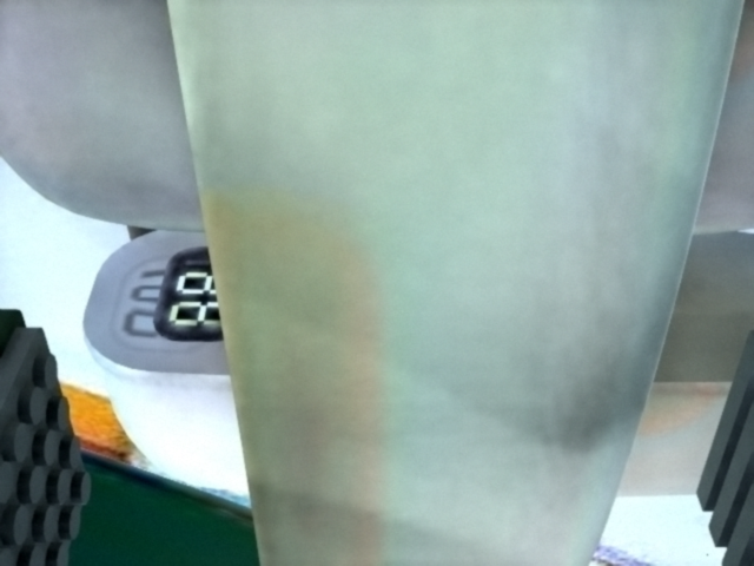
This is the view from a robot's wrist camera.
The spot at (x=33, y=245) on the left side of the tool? yes
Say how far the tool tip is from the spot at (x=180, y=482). 182 millimeters
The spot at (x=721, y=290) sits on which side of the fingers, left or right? right
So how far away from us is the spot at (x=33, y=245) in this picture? 194 millimeters
